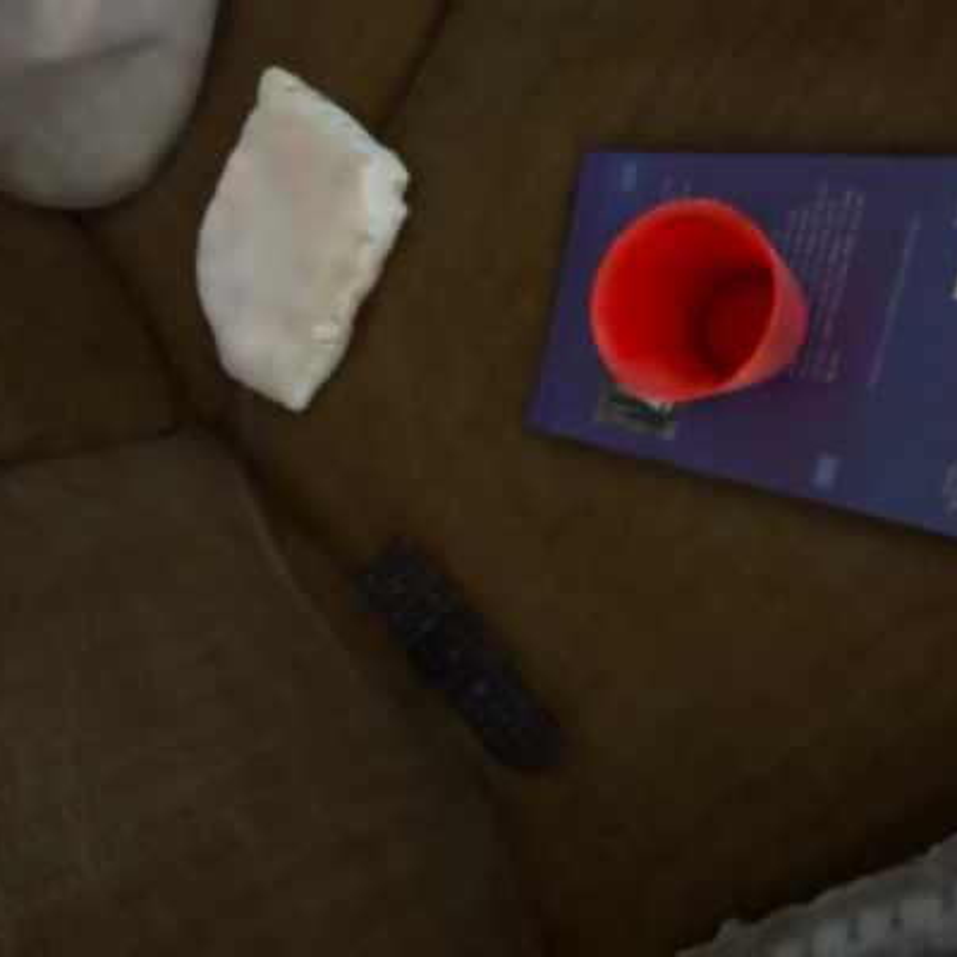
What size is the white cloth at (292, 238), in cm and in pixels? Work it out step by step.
Physical size ≈ 20.5 cm
Endpoints: (231, 375), (348, 114)
Size in pixels = √((348 − 231)² + (375 − 114)²) = 286 px
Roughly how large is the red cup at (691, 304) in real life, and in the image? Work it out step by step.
Physical size ≈ 8.0 cm
Endpoints: (598, 351), (782, 259)
Size in pixels = √((782 − 598)² + (351 − 259)²) = 206 px
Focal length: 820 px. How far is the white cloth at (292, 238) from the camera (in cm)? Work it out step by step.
Depth = focal length × physical size / size in pixels = 820 × 20.5 / 286 = 58.8 cm
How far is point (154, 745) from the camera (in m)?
0.41
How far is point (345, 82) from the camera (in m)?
0.57
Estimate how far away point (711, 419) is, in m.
0.40
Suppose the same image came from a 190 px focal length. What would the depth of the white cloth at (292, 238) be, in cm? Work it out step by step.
Depth = focal length × physical size / size in pixels = 190 × 20.5 / 286 = 13.6 cm
